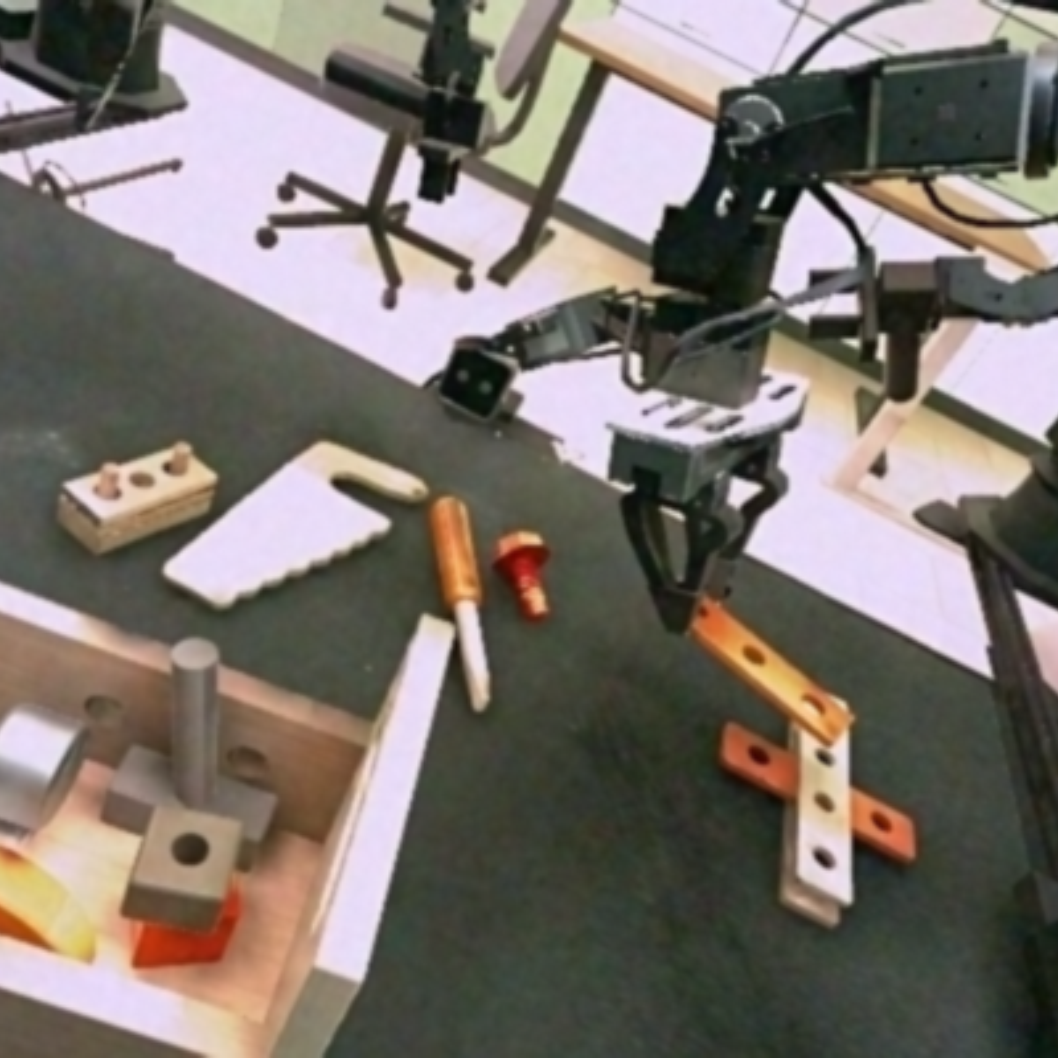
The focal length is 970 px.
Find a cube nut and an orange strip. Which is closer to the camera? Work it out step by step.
Cube nut: at (194, 860), depth ~ 30.7 cm
Orange strip: at (778, 678), depth ~ 47.3 cm
Depths: 30.7 < 47.3
Closer: cube nut
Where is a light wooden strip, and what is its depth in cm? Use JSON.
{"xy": [829, 831], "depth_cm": 47.8}
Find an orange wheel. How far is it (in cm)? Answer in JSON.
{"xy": [25, 911], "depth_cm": 24.6}
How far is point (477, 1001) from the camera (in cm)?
36.1
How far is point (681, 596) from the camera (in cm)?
46.0
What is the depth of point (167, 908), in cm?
28.9
